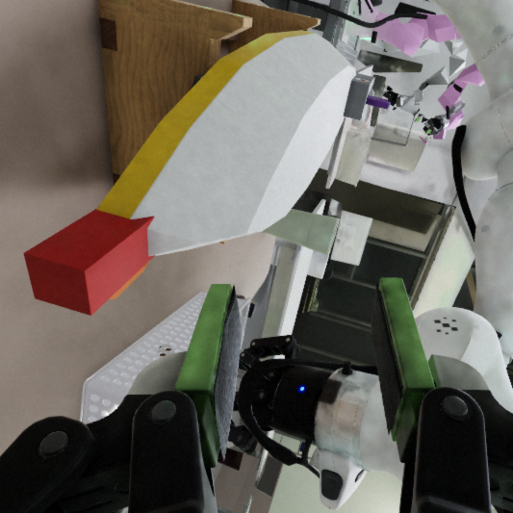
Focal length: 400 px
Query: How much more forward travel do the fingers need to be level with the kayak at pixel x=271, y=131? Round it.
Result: approximately 13 cm
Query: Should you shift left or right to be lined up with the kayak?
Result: left
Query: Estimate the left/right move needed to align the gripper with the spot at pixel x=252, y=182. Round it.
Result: left: 3 cm
